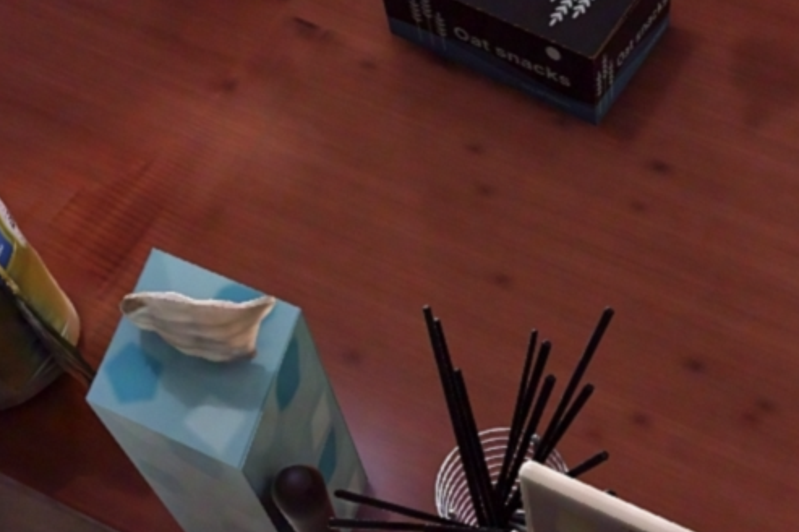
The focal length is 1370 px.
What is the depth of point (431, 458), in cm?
105.9
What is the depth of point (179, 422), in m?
0.793
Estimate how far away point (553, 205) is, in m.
1.177
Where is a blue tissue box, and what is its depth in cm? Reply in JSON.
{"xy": [224, 360], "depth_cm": 80.0}
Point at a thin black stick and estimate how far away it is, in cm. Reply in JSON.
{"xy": [602, 330], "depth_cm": 80.5}
